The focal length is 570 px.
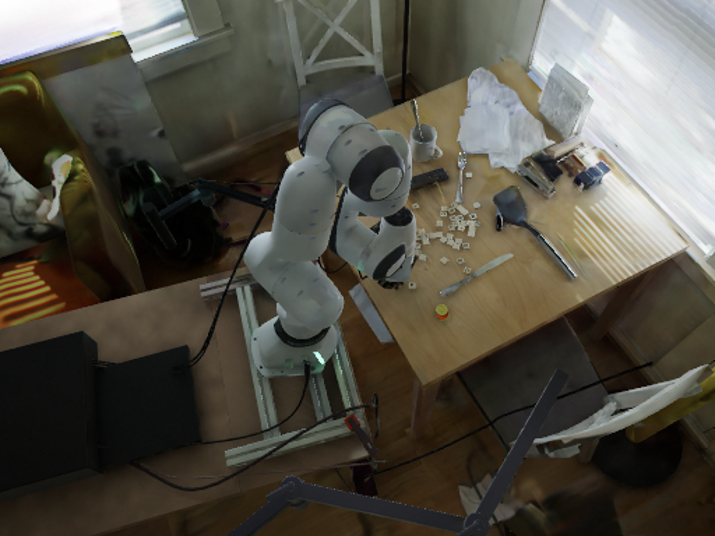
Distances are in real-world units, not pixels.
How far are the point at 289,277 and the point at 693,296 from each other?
4.524ft

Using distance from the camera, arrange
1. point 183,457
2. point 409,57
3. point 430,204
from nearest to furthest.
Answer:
point 183,457 < point 430,204 < point 409,57

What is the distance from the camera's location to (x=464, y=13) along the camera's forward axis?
234.2cm

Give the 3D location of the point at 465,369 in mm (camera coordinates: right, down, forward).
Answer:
(344, 322, 1825)

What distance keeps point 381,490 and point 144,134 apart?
179.3 centimetres

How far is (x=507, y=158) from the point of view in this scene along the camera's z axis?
184.4cm

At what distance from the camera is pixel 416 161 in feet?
6.148

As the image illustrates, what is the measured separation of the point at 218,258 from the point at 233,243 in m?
0.100

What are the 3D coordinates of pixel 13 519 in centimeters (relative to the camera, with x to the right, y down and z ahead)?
(-82.2, 60.2, 137.1)

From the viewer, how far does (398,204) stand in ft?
3.762

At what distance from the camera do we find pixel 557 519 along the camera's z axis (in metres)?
2.016

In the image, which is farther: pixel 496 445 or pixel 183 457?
pixel 496 445

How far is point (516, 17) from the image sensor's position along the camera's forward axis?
80.42 inches

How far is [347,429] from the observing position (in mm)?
1403

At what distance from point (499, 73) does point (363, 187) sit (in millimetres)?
1329

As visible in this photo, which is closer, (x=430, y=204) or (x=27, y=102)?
(x=430, y=204)

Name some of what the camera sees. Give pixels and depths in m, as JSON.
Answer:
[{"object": "meat tenderizer", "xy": [587, 173], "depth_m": 1.761}, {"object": "chair", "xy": [366, 94], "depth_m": 2.447}, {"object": "crumpled white sheet", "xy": [488, 92], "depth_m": 1.948}, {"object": "mug", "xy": [428, 144], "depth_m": 1.779}, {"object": "silver table knife", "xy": [475, 274], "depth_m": 1.654}, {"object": "paper towel", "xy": [483, 131], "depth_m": 1.883}]

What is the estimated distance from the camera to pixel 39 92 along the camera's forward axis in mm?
2053
